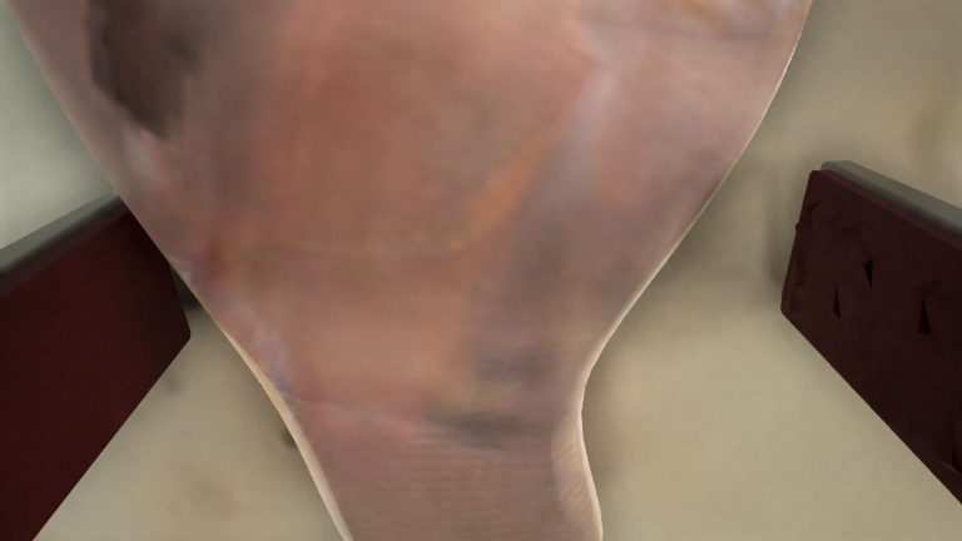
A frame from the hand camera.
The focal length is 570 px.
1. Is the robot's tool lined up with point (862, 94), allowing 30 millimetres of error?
No.
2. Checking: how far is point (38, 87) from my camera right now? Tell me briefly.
Close to 79 millimetres.
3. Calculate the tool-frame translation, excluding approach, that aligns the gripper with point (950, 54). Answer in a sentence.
Move the gripper 65 millimetres right and 25 millimetres up.
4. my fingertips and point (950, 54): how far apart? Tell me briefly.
About 71 millimetres straight-line.
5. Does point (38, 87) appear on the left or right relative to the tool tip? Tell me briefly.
Left!
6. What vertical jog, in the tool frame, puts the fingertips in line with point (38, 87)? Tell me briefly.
Looks like 21 millimetres up.
